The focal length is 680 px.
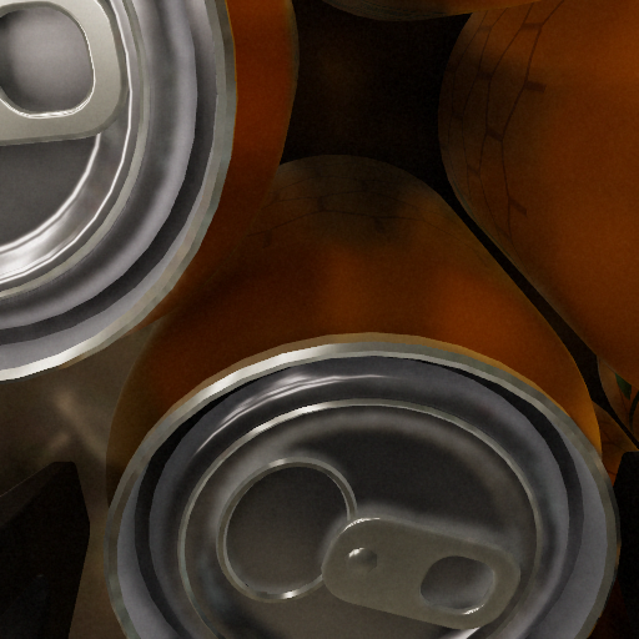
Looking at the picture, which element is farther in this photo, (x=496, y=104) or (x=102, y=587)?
(x=102, y=587)

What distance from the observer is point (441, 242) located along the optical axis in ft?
0.29

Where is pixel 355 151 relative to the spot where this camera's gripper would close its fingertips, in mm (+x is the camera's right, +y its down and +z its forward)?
(4, -61, 53)

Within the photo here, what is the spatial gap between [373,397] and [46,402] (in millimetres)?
127

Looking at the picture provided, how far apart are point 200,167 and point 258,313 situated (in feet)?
0.06

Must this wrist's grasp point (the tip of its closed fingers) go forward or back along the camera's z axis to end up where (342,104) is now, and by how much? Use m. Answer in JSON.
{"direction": "forward", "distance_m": 0.049}

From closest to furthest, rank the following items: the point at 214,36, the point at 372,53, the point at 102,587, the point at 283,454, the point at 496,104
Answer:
the point at 214,36
the point at 283,454
the point at 496,104
the point at 372,53
the point at 102,587

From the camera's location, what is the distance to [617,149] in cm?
6.6

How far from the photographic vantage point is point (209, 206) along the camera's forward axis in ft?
0.19

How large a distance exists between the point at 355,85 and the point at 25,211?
0.316ft

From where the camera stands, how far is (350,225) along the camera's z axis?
8.7 centimetres

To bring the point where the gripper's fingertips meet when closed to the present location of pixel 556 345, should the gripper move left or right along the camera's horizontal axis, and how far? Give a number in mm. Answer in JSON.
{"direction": "right", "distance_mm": 24}

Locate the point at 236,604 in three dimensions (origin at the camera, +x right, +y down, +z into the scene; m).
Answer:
(-0.010, 0.034, 0.082)

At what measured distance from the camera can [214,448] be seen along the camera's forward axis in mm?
72

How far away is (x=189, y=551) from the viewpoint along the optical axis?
77 millimetres

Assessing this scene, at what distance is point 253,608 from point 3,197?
55mm

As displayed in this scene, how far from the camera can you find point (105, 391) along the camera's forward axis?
0.17m

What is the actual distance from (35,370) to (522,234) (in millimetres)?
61

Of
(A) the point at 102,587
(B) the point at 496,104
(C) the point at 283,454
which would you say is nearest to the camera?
(C) the point at 283,454

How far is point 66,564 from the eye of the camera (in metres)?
0.09

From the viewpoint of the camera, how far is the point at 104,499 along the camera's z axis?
0.601 feet

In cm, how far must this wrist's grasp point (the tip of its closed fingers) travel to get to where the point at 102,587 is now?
13.0

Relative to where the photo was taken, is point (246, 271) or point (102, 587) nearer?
point (246, 271)

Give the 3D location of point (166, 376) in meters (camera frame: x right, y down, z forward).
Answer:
(-0.017, 0.006, 0.076)

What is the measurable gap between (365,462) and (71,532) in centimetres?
4.5

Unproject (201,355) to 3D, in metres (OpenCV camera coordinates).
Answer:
(-0.013, 0.004, 0.073)

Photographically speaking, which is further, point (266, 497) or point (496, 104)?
point (496, 104)
